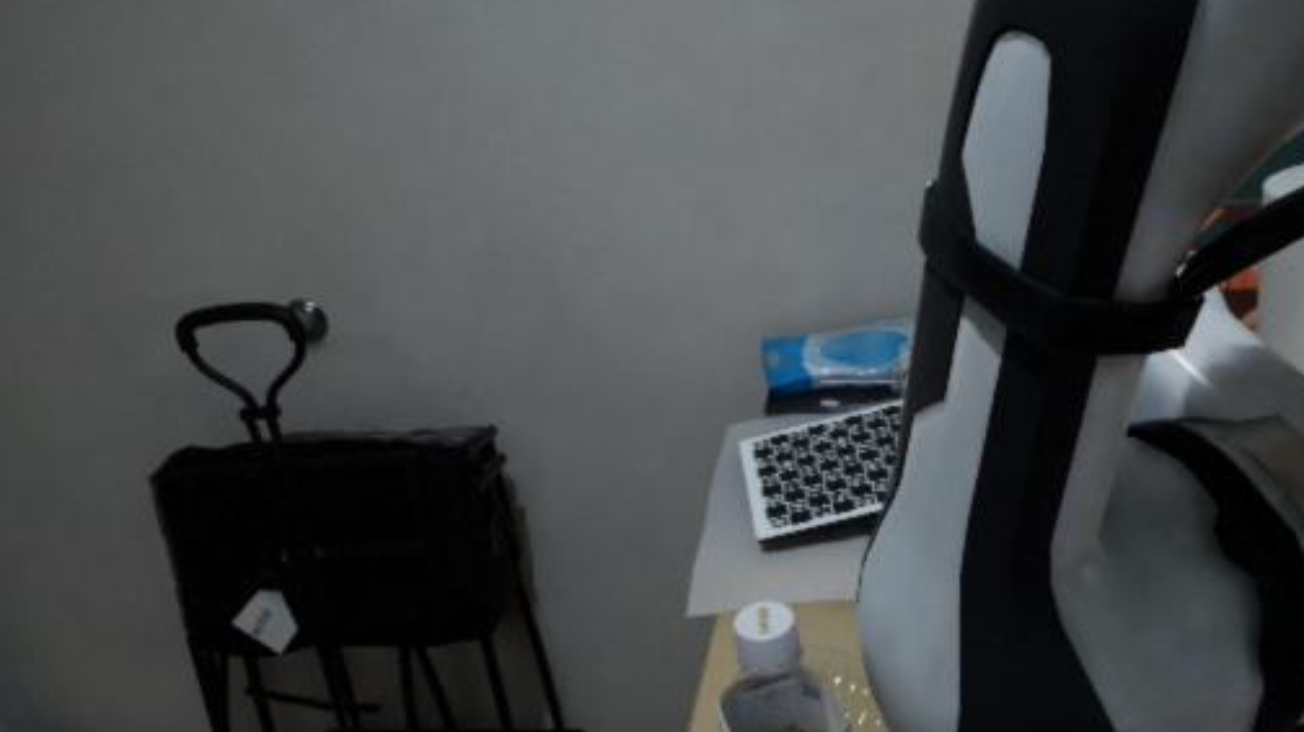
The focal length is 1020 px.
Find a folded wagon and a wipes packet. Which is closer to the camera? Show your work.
Folded wagon: at (438, 536), depth: about 131.9 cm
Wipes packet: at (818, 360), depth: about 119.7 cm
Compare the depths: 119.7 < 131.9
Answer: wipes packet
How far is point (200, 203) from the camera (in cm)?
140.0
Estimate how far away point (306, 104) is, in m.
1.309
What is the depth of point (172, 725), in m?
1.887
